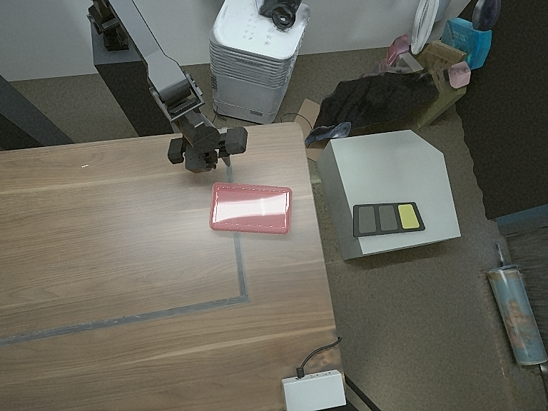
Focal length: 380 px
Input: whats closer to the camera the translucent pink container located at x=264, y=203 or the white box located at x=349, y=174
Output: It looks like the translucent pink container is nearer.
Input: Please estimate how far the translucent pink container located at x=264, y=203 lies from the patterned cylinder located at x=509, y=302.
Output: Approximately 1.52 metres.
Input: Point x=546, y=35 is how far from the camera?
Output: Estimated at 1.52 metres.
